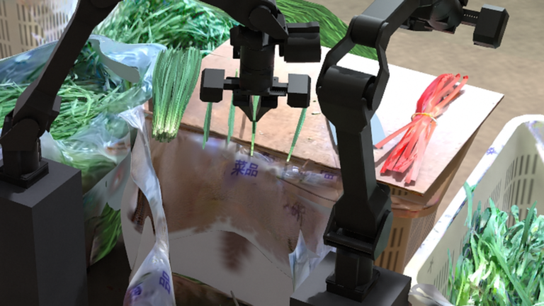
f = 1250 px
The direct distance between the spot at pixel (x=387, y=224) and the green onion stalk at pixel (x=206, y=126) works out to 57 centimeters.
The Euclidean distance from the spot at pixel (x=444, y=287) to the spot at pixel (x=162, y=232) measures 51 centimeters.
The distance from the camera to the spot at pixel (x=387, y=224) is 184 centimeters.
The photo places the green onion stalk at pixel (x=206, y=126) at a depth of 231 centimeters.
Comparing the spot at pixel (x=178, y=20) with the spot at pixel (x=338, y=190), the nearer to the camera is the spot at pixel (x=338, y=190).
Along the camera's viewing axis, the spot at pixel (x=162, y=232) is 225 centimeters out.
